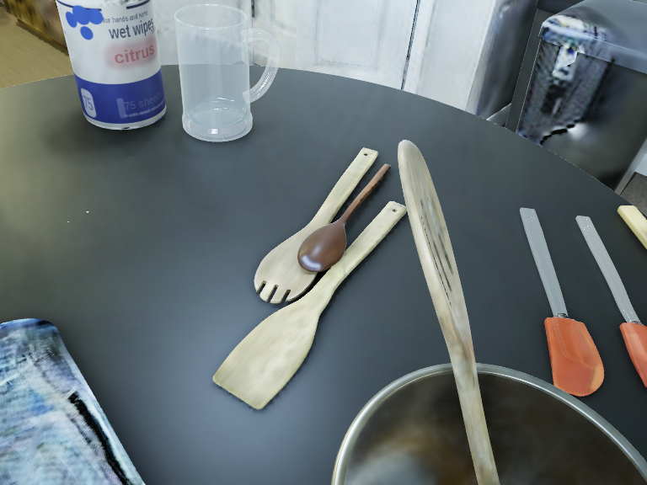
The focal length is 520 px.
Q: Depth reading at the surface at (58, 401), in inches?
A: 14.9 inches
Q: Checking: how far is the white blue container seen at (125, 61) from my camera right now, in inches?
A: 25.1 inches
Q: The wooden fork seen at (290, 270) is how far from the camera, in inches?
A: 20.2 inches
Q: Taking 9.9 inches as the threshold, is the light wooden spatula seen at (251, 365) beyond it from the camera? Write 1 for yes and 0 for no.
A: 1
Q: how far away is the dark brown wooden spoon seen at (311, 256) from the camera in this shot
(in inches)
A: 20.2 inches
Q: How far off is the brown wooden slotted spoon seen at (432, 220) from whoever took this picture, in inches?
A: 9.1 inches
